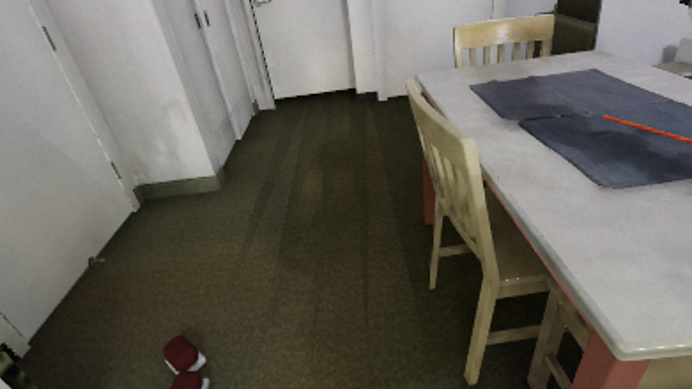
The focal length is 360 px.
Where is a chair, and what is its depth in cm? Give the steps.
Position in the image: (510, 250)
Endpoints: (410, 79), (514, 341)
Apparent span = sqrt((514 - 410)**2 + (341 - 79)**2) = 282 px
Real span ~ 81.5 cm
Distance = focal length * real span / apparent span = 360 * 81.5 / 282 = 104.0 cm
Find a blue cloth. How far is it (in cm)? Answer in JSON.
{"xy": [618, 158], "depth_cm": 77.4}
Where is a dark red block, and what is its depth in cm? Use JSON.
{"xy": [184, 361], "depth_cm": 123.0}
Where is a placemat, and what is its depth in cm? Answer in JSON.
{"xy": [528, 96], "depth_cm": 112.2}
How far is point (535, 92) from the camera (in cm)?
113.9
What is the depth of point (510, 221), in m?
1.08
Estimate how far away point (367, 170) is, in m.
2.30
